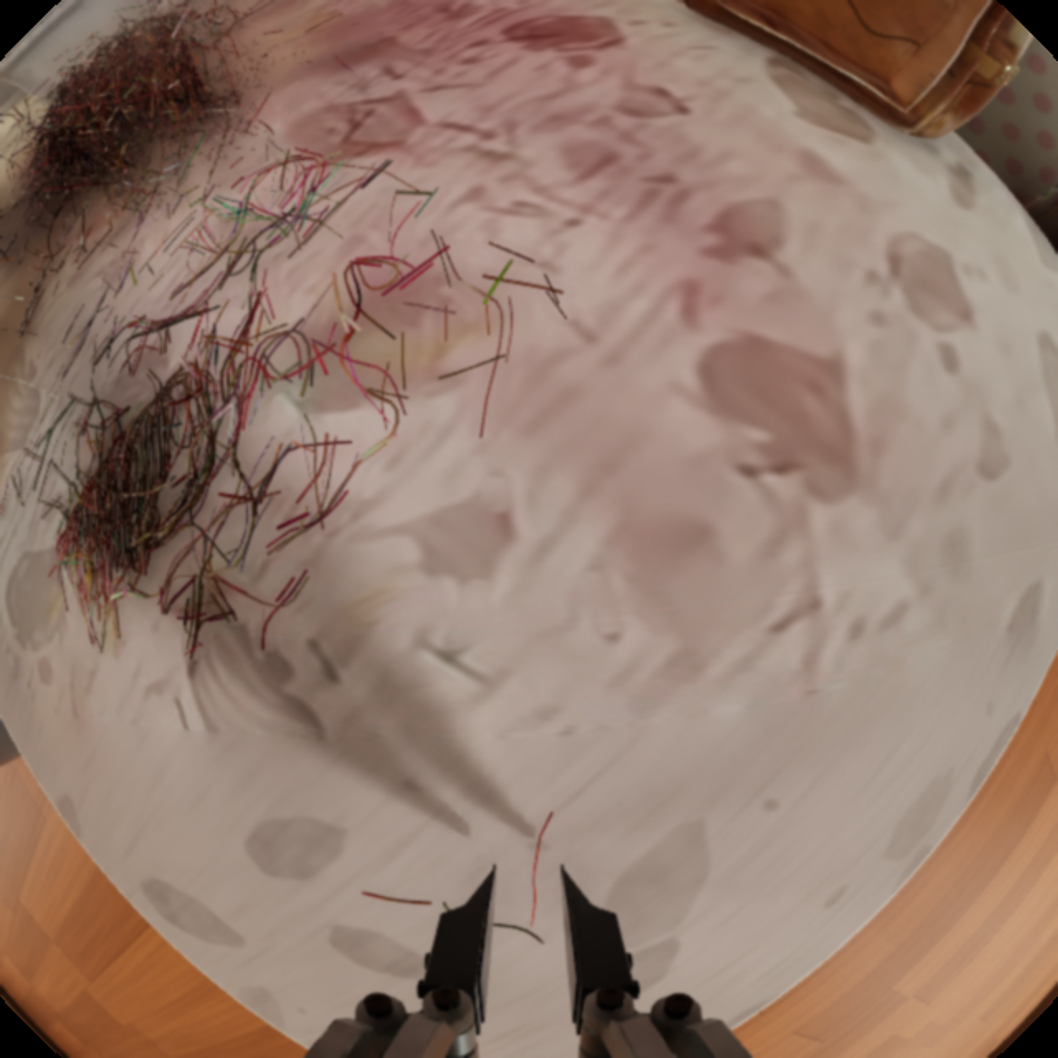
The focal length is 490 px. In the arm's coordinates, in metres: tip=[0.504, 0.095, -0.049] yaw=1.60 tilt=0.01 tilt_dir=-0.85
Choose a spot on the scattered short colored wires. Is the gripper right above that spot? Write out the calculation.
Scattered short colored wires: at (237, 404)
Spot straight below the gripper: (528, 853)
Offset right in the picture ~ -0.102 m
Offset up in the picture ~ 0.150 m
Picture right, in the arm's axes = (cos(yaw), sin(yaw)) = (cos(1.60), sin(1.60)) = (-0.029, 1.000)
Picture up, in the arm's axes = (-sin(yaw), cos(yaw)) = (-1.000, -0.029)
Move = offset right * picture right + offset up * picture up = -0.102 * (-0.029, 1.000) + 0.150 * (-1.000, -0.029) = (-0.147, -0.106) m
New position = tip + move = (0.504, 0.095) + (-0.147, -0.106) = (0.357, -0.011) m
Length of the move = sqrt((-0.147)**2 + (-0.106)**2) = 0.181 m
Lined up (within 0.02 m)? 0.181 >= 0.02, so no
